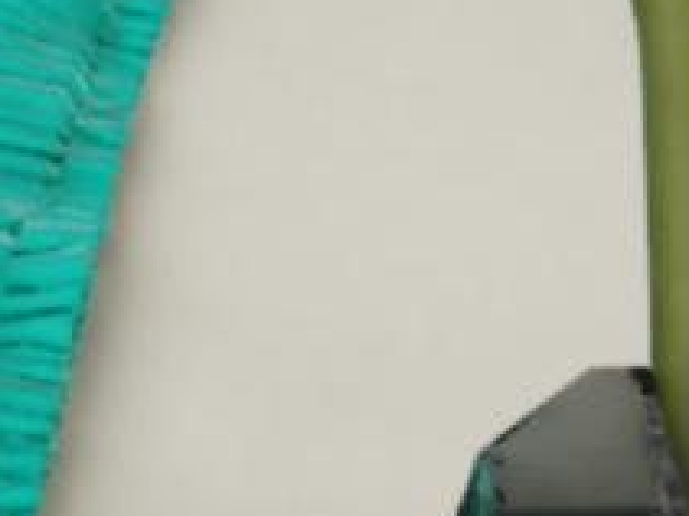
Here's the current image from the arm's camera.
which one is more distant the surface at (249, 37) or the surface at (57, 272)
The surface at (249, 37).
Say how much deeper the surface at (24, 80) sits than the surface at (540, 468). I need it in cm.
Around 16.9 centimeters.
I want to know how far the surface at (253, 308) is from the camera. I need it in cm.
Around 25.3 centimeters.
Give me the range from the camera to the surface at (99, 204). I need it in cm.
Around 24.9 centimeters.
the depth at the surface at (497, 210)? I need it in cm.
Around 26.6 centimeters.
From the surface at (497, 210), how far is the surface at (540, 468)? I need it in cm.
Around 18.4 centimeters.
